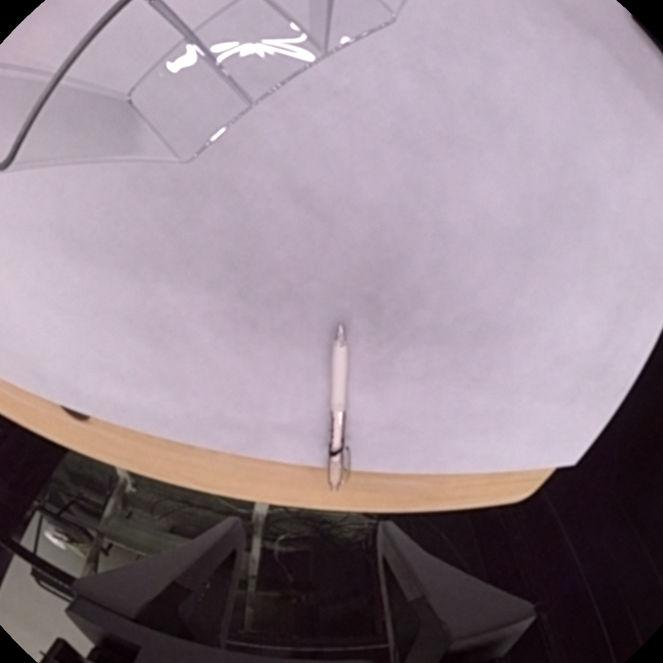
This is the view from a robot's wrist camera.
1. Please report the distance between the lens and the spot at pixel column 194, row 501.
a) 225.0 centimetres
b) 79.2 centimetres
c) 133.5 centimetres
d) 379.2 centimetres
c
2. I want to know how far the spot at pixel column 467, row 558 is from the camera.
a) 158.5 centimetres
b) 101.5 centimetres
b
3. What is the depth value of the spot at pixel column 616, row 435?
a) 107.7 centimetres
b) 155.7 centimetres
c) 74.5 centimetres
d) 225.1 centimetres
c
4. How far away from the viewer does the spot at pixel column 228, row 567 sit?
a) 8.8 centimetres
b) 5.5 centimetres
a
